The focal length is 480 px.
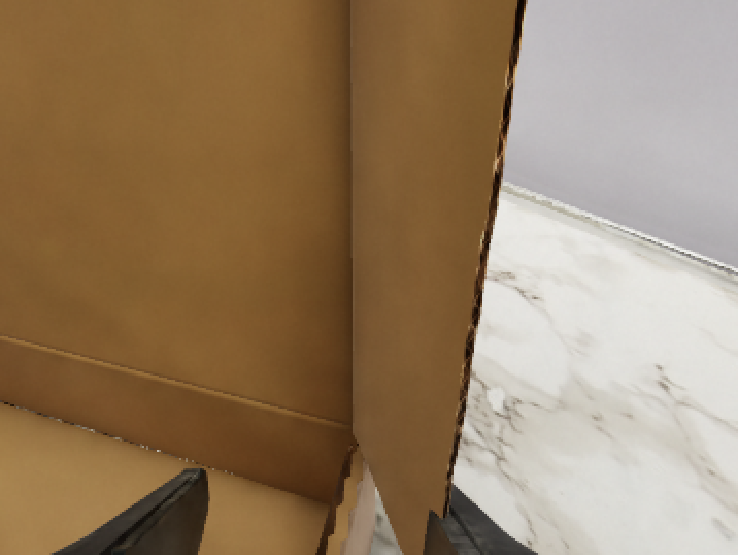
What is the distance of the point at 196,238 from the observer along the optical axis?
0.457 feet

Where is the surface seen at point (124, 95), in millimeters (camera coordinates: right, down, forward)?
(-66, -50, 117)

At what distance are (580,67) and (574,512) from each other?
0.817 ft

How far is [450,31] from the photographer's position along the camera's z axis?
0.057m

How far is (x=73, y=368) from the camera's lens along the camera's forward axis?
19.8 cm

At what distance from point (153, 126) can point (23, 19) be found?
0.143 ft

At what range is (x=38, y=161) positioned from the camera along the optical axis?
0.454 feet

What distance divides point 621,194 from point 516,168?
0.078 meters

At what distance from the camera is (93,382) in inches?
7.93

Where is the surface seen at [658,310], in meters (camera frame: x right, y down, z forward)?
(0.157, 0.011, 0.276)

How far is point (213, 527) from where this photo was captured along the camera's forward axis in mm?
206

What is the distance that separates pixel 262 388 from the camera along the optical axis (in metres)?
0.170

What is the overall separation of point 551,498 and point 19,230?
22.7 cm

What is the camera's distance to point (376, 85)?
8.5cm

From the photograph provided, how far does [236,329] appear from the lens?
0.157m

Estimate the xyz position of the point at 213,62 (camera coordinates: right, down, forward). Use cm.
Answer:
(-3.9, -5.4, 10.6)

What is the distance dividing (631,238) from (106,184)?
1.110ft

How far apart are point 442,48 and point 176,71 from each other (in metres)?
0.080
